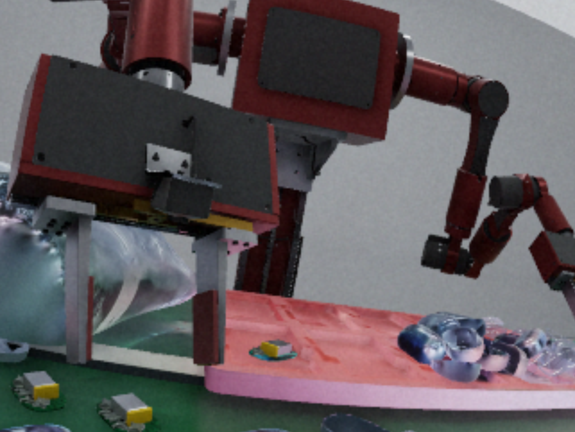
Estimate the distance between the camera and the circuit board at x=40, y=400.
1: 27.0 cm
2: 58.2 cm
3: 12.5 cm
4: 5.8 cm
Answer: 1
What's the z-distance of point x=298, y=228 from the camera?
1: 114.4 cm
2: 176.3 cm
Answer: 1
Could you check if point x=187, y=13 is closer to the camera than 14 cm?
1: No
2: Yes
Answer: 1
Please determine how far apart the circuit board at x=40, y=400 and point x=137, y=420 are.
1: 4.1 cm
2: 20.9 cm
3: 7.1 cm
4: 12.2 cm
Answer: 3
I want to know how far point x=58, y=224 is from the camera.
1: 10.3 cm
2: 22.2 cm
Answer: 2
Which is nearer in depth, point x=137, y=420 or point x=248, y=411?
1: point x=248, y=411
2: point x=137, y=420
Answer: 2
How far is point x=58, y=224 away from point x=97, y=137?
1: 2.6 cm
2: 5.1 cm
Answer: 2
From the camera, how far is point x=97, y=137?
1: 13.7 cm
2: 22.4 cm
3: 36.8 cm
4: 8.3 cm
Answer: 2
